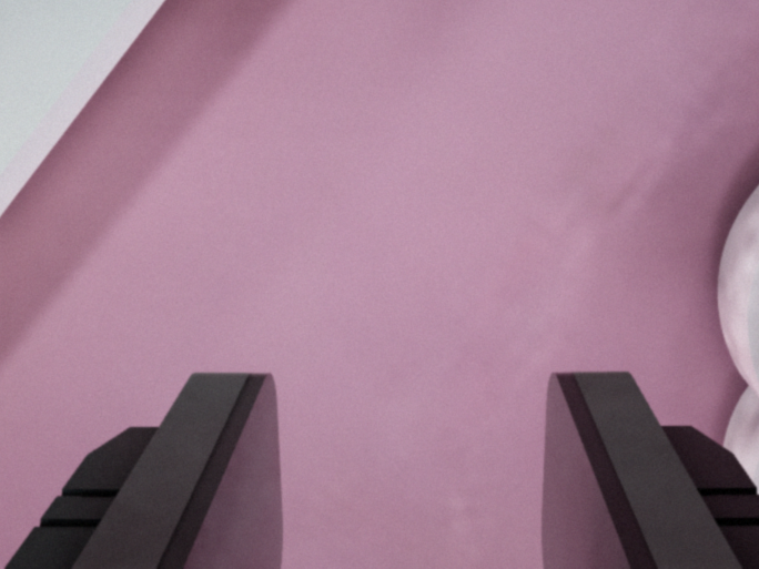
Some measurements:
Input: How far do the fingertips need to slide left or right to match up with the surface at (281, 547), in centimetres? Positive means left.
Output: +1.3
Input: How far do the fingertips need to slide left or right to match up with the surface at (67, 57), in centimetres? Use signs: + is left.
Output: +4.8
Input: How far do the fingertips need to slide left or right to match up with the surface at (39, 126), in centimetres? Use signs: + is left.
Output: +5.3
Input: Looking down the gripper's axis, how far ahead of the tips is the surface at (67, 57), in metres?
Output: 0.058
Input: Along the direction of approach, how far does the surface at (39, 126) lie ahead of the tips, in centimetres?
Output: 6.0
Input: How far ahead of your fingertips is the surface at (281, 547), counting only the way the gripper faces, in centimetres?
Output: 0.6
